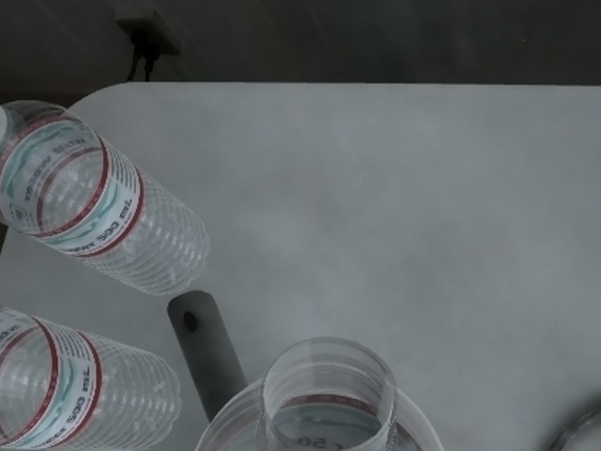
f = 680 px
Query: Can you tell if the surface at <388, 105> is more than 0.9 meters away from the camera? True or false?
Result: False.
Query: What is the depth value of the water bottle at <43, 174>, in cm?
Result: Approx. 30.1 centimeters.
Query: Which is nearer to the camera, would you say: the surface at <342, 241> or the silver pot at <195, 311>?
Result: The silver pot at <195, 311>.
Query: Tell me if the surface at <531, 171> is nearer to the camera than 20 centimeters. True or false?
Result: False.
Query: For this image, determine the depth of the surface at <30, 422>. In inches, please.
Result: Approx. 11.6 inches.
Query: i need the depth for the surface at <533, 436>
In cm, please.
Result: Approx. 36.1 centimeters.
